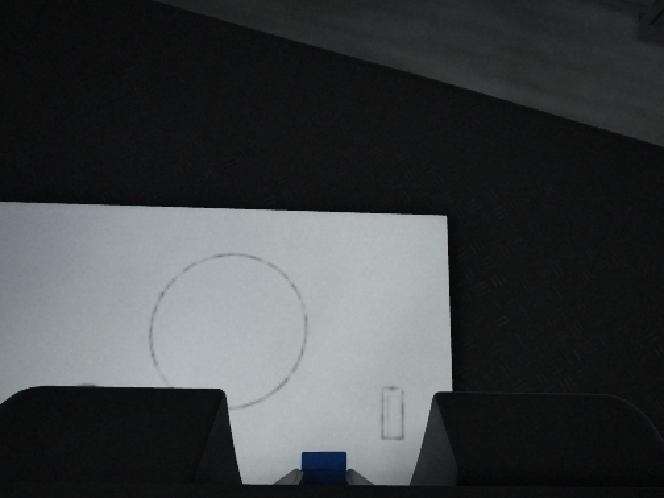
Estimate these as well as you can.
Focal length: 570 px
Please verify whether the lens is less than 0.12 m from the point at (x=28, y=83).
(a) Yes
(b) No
b
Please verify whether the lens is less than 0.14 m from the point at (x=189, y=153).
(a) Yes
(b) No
b
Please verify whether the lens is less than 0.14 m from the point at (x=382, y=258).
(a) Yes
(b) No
b
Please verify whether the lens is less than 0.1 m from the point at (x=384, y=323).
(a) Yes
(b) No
b
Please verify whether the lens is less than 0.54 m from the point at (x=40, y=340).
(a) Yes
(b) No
a
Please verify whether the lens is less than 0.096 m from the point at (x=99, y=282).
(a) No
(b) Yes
a
